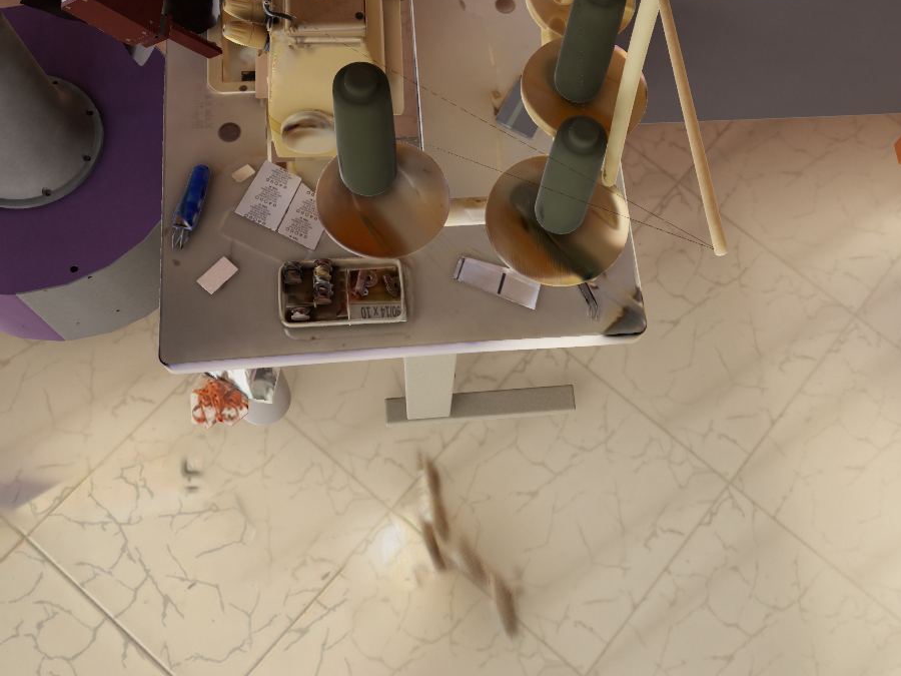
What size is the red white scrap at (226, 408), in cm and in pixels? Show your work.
Actual size ≈ 8.6 cm
Opposite edges: (191, 397), (246, 415)
Size in the image = √((246 - 191)² + (415 - 397)²) = 58 px
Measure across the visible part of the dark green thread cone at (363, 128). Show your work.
Actual size ≈ 5.1 cm
Opposite edges: (335, 131), (394, 125)
Size in the image = √((394 - 335)² + (131 - 125)²) = 59 px
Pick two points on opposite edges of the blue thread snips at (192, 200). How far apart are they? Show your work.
Actual size ≈ 10.7 cm
Opposite edges: (172, 248), (207, 166)
Size in the image = √((207 - 172)² + (248 - 166)²) = 89 px
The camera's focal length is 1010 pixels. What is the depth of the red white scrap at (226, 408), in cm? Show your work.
Distance from the camera = focal length · actual size / size in the image = 1010 · 8.6 / 58 = 149.8 cm
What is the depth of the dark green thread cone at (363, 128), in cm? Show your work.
Distance from the camera = focal length · actual size / size in the image = 1010 · 5.1 / 59 = 87.3 cm
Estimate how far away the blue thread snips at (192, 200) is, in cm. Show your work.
Distance from the camera = focal length · actual size / size in the image = 1010 · 10.7 / 89 = 121.4 cm
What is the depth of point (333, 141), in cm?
111.3
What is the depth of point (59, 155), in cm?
166.0
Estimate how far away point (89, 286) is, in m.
1.678
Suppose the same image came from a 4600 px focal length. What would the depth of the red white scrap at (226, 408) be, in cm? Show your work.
Distance from the camera = focal length · actual size / size in the image = 4600 · 8.6 / 58 = 682.1 cm
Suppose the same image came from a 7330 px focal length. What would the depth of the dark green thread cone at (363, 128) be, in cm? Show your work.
Distance from the camera = focal length · actual size / size in the image = 7330 · 5.1 / 59 = 633.6 cm
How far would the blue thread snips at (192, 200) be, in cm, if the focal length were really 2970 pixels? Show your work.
Distance from the camera = focal length · actual size / size in the image = 2970 · 10.7 / 89 = 357.1 cm
